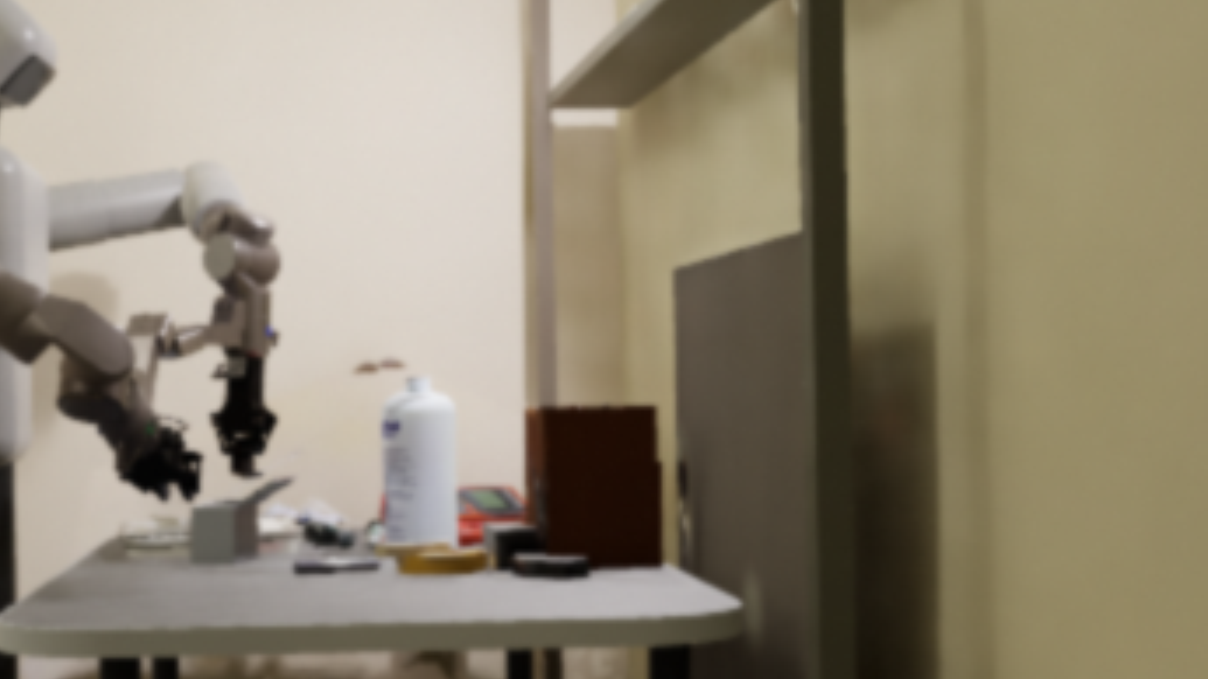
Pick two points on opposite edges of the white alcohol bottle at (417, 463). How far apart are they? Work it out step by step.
Actual span ~ 8.6 cm
Edge pixels: (382, 465), (454, 462)
Apparent span = sqrt((454 - 382)**2 + (465 - 462)**2) = 72 px
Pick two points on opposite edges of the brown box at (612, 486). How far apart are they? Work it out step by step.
Actual span ~ 15.6 cm
Edge pixels: (525, 486), (661, 486)
Apparent span = 661 - 525 = 136 px
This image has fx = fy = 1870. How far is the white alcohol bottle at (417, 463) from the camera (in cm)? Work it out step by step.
Depth = focal length * actual span / apparent span = 1870 * 8.6 / 72 = 223.4 cm
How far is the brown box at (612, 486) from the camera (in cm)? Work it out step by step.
Depth = focal length * actual span / apparent span = 1870 * 15.6 / 136 = 214.5 cm
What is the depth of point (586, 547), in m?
2.01
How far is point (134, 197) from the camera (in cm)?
257.2
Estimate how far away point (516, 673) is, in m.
2.63
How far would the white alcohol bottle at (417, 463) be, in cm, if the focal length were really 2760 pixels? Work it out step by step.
Depth = focal length * actual span / apparent span = 2760 * 8.6 / 72 = 329.7 cm
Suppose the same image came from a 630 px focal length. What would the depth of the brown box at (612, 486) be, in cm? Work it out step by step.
Depth = focal length * actual span / apparent span = 630 * 15.6 / 136 = 72.3 cm
